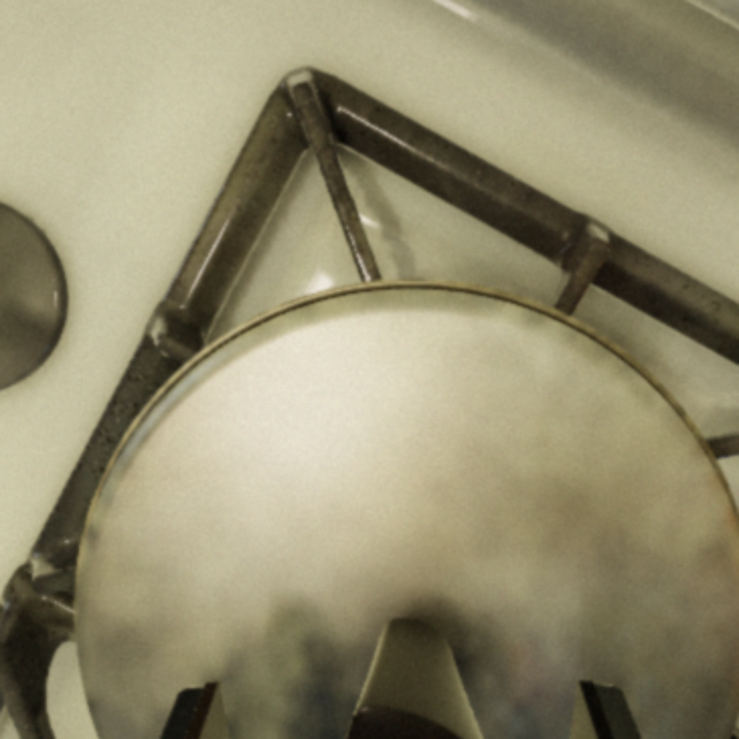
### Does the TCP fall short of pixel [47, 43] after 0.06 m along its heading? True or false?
true

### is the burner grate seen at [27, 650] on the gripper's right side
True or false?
false

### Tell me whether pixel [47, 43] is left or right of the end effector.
left

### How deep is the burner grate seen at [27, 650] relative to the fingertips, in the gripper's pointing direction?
approx. 0.08 m

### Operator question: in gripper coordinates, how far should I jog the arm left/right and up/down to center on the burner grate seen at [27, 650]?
left by 0.14 m; down by 0.09 m

